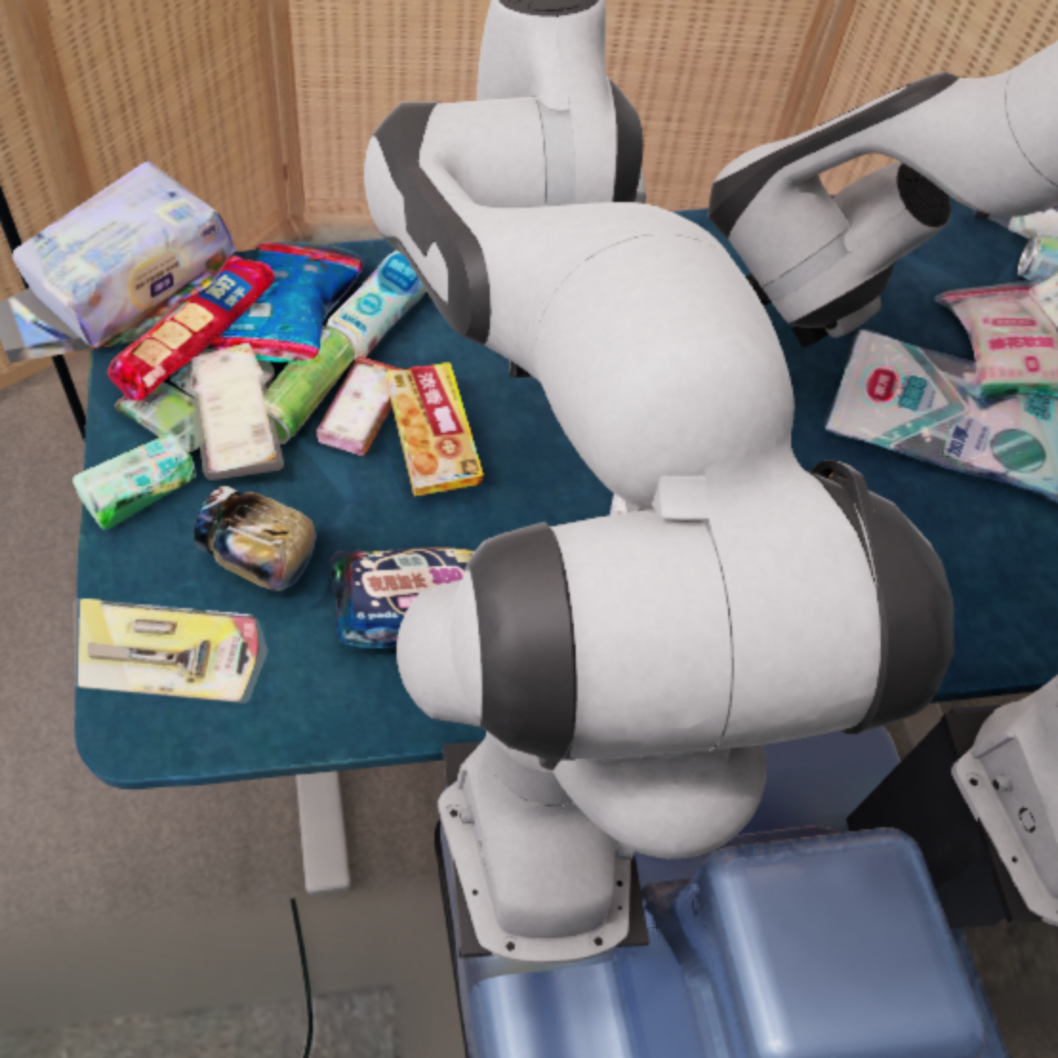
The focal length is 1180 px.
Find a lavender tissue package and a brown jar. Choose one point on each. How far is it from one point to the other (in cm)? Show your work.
Lavender tissue package: pixel (155, 243), depth ≈ 142.8 cm
Brown jar: pixel (237, 542), depth ≈ 122.0 cm
Offset in the image plane ≈ 38.4 cm
Depth offset = 142.8 − 122.0 = 20.8 cm
Distance = √(offset in the image plane² + depth offset²) = √(38.4² + 20.8²) = 43.7 cm
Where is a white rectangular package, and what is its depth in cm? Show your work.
Location: (250, 431)
Edge pixels: (196, 417), (266, 406)
Apparent size = √((266 − 196)² + (417 − 406)²) = 71 px
True size ≈ 8.5 cm
Depth = focal length × true size ÷ apparent size = 1180 × 8.5 ÷ 71 = 141.3 cm
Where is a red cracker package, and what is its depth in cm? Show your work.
Location: (134, 366)
Edge pixels: (119, 388), (264, 263)
Apparent size = √((264 − 119)² + (388 − 263)²) = 191 px
True size ≈ 23.9 cm
Depth = focal length × true size ÷ apparent size = 1180 × 23.9 ÷ 191 = 147.7 cm
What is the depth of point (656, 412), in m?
0.49
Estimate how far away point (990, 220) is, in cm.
153.9
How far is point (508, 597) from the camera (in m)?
0.49
